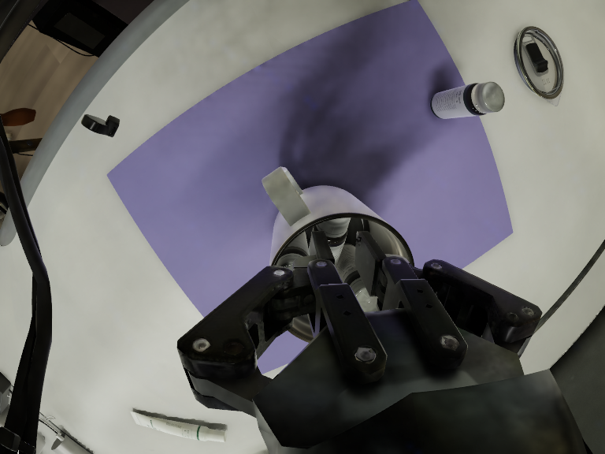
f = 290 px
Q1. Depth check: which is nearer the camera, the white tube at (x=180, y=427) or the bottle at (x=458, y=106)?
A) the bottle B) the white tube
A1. A

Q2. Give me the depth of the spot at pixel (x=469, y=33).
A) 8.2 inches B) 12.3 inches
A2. A

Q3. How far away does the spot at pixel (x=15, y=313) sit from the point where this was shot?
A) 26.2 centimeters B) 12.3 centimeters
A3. A

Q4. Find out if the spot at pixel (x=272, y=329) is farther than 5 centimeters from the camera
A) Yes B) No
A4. A

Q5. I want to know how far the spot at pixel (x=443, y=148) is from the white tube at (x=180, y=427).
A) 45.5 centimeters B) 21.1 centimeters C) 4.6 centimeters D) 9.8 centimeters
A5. A

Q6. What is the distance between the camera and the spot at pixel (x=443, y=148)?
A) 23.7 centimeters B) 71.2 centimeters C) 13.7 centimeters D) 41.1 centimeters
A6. A

